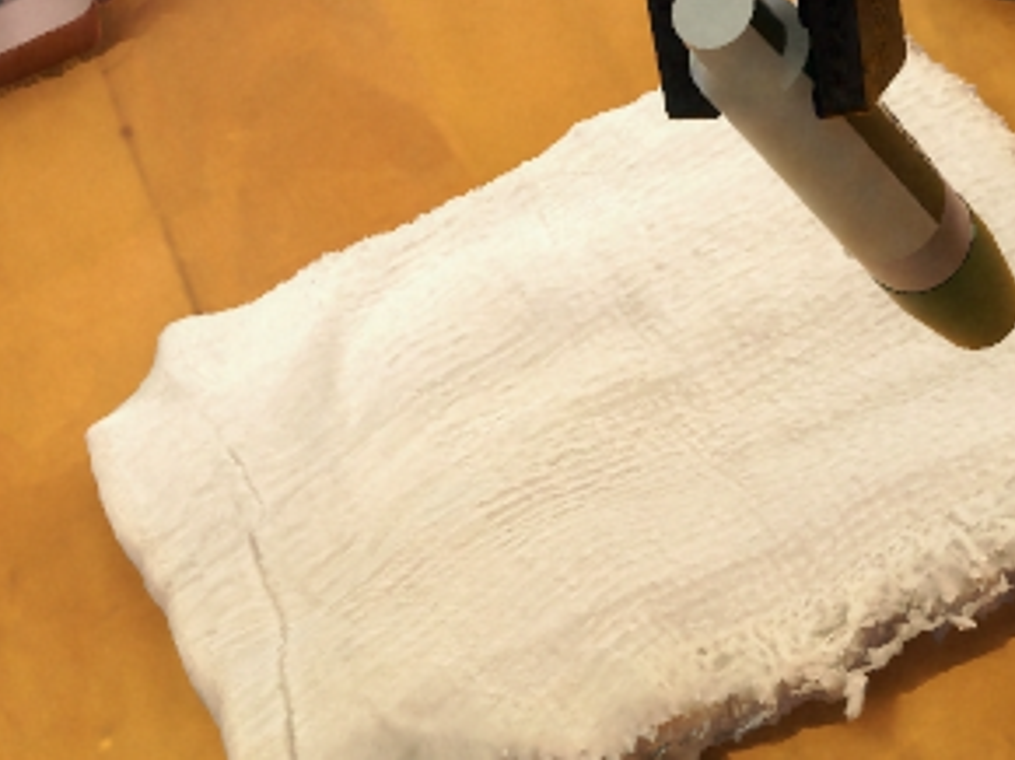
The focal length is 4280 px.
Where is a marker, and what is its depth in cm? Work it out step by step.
Position in the image: (848, 176)
Opposite edges: (801, 200), (894, 115)
Apparent size = √((894 − 801)² + (200 − 115)²) = 126 px
Physical size ≈ 1.7 cm
Depth = focal length × physical size ÷ apparent size = 4280 × 1.7 ÷ 126 = 57.7 cm
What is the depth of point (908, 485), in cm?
87.7
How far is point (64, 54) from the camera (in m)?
1.185
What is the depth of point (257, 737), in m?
0.893
